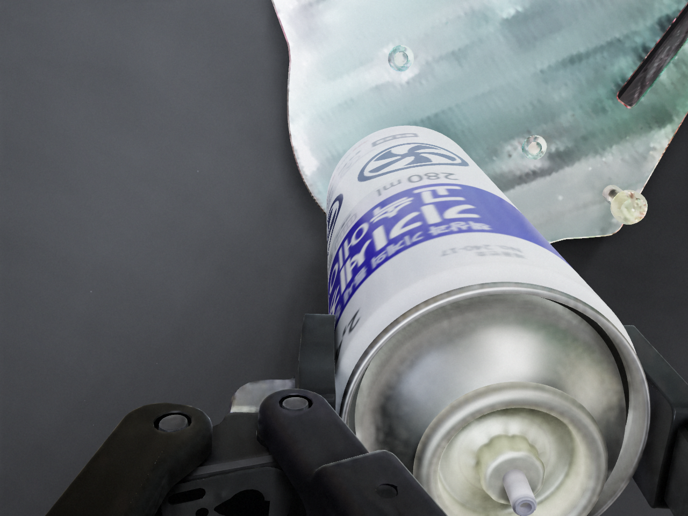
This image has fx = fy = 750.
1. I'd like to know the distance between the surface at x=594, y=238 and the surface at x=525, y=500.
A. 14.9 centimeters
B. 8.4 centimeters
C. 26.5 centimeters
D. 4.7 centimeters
C
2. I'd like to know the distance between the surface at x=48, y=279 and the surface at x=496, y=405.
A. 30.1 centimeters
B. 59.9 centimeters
A
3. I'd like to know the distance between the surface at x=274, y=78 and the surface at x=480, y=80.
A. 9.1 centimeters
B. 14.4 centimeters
A
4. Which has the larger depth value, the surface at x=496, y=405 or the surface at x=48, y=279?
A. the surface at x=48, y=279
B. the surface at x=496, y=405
A
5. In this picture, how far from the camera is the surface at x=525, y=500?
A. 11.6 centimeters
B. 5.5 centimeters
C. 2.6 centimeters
A
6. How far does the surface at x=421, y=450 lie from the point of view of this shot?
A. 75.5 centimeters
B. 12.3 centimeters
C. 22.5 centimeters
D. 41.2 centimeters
B
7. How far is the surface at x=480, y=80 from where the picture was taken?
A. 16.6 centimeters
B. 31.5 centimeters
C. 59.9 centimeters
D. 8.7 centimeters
B
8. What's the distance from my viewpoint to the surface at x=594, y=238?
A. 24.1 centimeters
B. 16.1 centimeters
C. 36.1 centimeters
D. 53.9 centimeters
C
